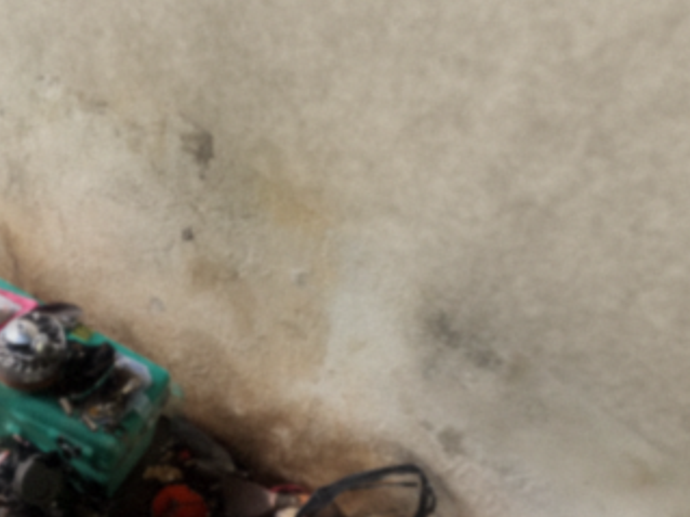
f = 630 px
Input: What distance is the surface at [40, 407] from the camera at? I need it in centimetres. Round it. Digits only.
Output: 89
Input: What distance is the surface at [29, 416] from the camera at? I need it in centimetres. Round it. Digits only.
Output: 91
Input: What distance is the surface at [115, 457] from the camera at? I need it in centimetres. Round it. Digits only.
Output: 90
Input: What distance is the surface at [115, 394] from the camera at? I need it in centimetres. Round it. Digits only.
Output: 96
